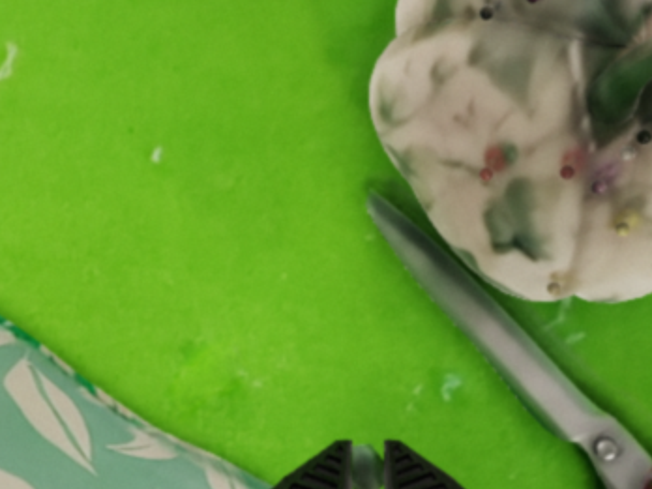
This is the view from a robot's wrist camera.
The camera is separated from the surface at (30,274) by 22.6 cm.
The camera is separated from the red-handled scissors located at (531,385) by 20.4 cm.
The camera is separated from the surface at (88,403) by 22.4 cm.
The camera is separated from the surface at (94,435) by 22.5 cm.
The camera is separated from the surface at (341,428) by 21.9 cm.
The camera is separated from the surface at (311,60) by 20.8 cm.
